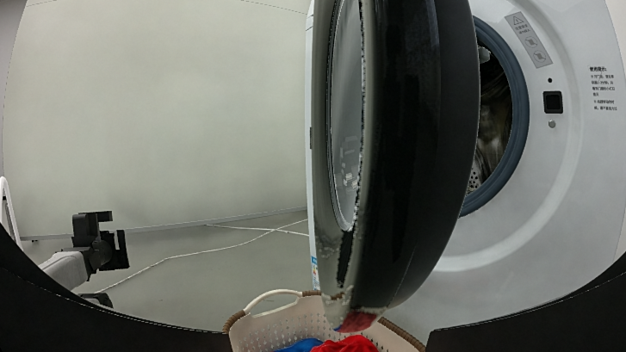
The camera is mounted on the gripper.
1. Based on the hand-eye camera, up or down to aim at point (523, 146)?
Options: up | down
up
2. How far must I push the gripper forward so the fingertips line up with the beige laundry basket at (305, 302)?
Options: 13.2 in | 44.4 in | 29.7 in | 19.8 in
13.2 in
3. Is the beige laundry basket on the left or right of the gripper as seen in the photo?
Options: left | right
left
